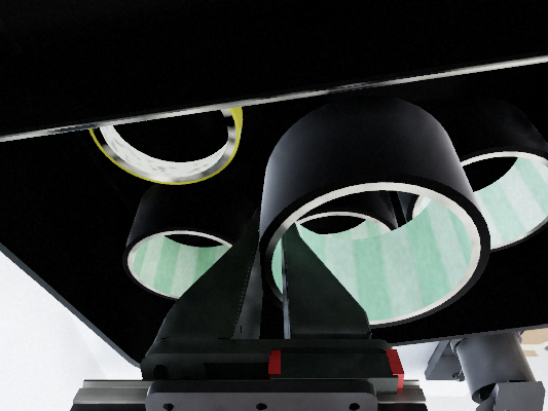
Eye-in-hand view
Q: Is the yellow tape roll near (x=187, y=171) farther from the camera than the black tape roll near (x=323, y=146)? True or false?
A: true
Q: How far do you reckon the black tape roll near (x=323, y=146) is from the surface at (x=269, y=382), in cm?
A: 8.2 centimetres
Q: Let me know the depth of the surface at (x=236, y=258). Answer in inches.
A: 5.4 inches
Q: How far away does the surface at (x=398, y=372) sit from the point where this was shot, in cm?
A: 9.3 centimetres
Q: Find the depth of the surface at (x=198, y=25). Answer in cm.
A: 20.6 centimetres
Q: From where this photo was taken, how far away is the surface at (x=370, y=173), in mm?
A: 126 millimetres
